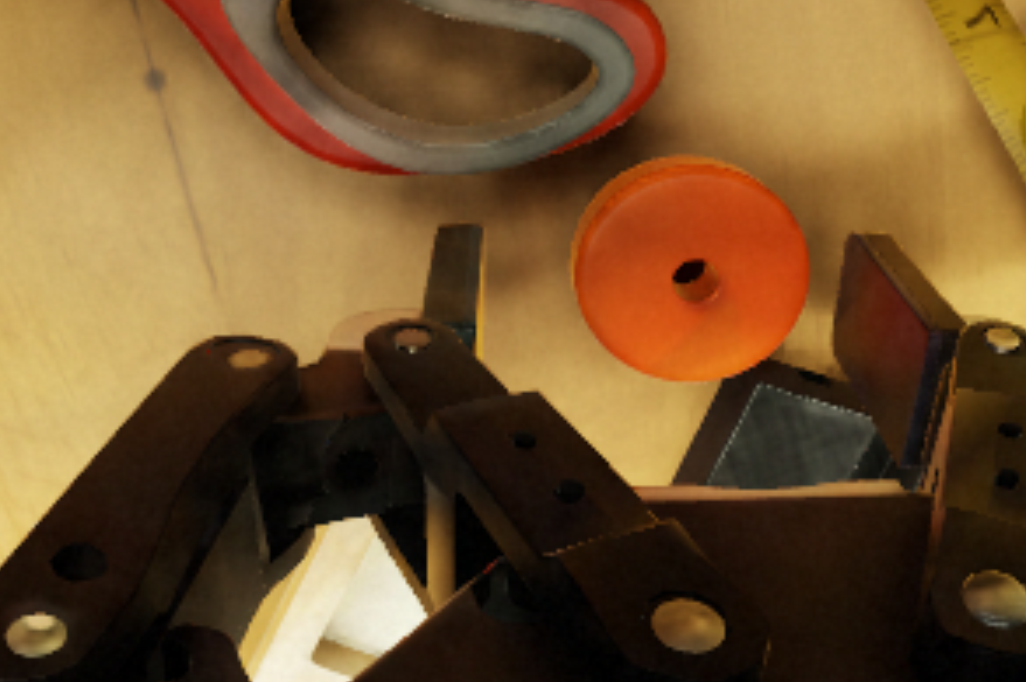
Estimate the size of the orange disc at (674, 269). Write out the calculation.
Physical size ~ 3.8 cm
Opposite edges: (570, 269), (808, 269)
Size in pixels = 808 - 570 = 238 px
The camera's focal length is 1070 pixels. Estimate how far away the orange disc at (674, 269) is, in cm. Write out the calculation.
Depth = focal length * physical size / size in pixels = 1070 * 3.8 / 238 = 17.1 cm
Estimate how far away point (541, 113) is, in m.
0.163
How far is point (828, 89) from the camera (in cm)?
16.5
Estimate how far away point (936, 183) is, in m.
0.170
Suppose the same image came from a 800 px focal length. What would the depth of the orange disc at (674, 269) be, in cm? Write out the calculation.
Depth = focal length * physical size / size in pixels = 800 * 3.8 / 238 = 12.8 cm
